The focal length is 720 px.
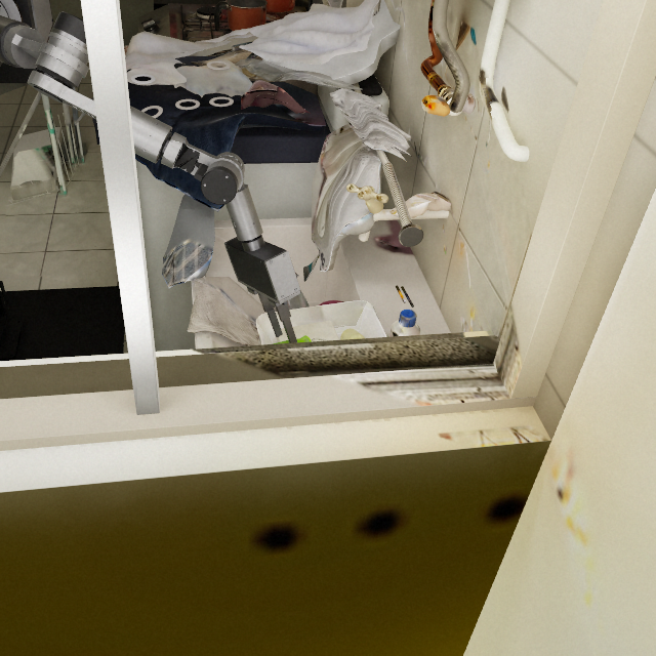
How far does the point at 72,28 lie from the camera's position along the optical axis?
3.325ft

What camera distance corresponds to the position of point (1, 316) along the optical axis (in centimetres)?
209.3

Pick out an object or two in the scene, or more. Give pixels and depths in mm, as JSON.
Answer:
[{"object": "crumpled rag", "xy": [227, 320], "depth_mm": 1438}, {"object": "white cloth", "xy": [310, 34], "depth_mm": 1740}, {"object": "partly plaid cloth", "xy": [198, 234], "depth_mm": 1542}]

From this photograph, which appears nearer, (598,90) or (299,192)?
(598,90)

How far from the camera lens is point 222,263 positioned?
1.605 metres

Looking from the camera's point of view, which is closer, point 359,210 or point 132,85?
point 359,210

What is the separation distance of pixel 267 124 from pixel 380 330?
568 mm

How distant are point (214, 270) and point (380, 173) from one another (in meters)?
0.414

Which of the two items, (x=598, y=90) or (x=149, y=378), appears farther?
(x=149, y=378)

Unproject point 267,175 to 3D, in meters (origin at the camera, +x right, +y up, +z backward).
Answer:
(-0.148, 0.369, -1.754)

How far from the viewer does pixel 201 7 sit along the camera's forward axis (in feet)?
9.099

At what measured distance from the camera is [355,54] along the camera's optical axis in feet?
5.594

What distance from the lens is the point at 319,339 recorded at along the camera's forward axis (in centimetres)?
131.9

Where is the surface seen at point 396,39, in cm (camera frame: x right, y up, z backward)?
(15.7, 66.7, -167.0)

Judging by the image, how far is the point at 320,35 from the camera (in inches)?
67.99

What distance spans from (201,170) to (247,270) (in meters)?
0.208

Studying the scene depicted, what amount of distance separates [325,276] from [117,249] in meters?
0.994

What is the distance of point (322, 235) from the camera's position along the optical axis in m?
1.508
